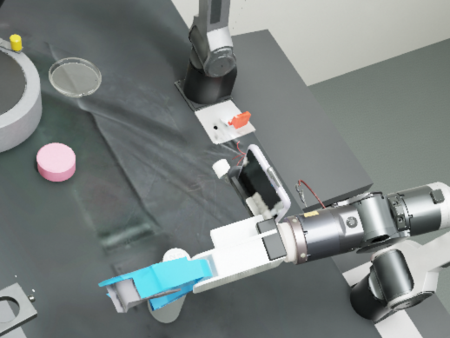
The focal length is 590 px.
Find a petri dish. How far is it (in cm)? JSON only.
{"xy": [65, 79], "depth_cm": 111.6}
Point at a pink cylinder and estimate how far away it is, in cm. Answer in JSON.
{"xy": [54, 165], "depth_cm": 98.1}
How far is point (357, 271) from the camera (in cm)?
111.0
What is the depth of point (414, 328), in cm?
108.0
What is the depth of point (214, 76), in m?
1.083
